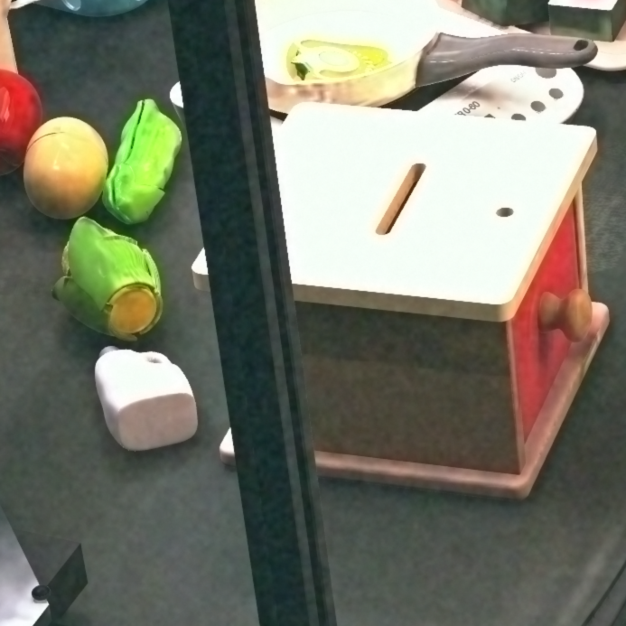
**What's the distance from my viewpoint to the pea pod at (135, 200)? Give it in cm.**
183

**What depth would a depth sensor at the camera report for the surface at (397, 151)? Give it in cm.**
167

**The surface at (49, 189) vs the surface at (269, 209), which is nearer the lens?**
surface at (269, 209)

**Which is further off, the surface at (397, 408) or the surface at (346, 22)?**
surface at (346, 22)

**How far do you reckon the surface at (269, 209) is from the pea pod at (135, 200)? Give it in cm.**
71

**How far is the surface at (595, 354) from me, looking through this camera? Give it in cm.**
171

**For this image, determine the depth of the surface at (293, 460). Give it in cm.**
117

